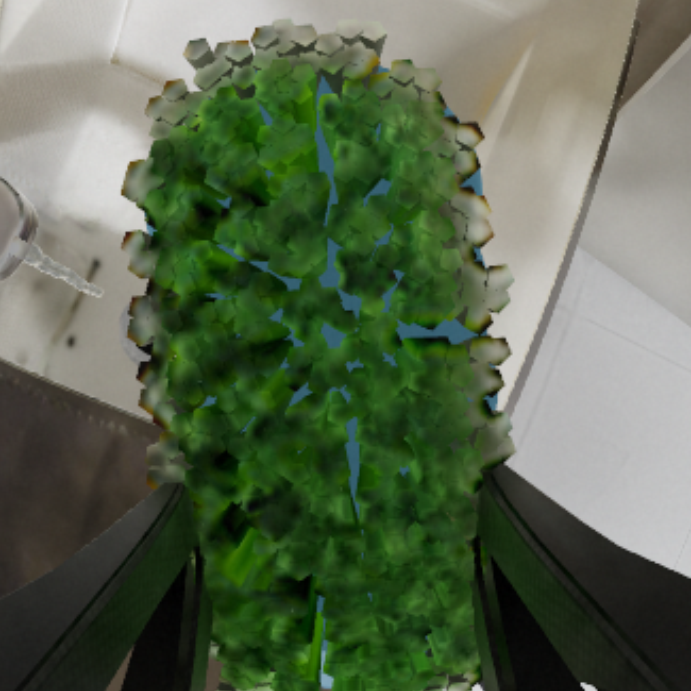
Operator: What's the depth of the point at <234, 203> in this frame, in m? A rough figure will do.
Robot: 0.08m or so.
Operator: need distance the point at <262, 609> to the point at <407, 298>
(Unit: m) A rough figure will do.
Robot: Estimated: 0.05m.
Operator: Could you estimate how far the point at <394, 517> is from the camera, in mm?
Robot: Its depth is about 88mm.
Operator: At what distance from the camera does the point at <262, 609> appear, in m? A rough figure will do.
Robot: It's 0.09m away.
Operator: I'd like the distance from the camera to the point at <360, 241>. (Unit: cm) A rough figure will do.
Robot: The camera is 8cm from the point at <360, 241>.
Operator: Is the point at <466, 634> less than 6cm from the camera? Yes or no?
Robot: No.
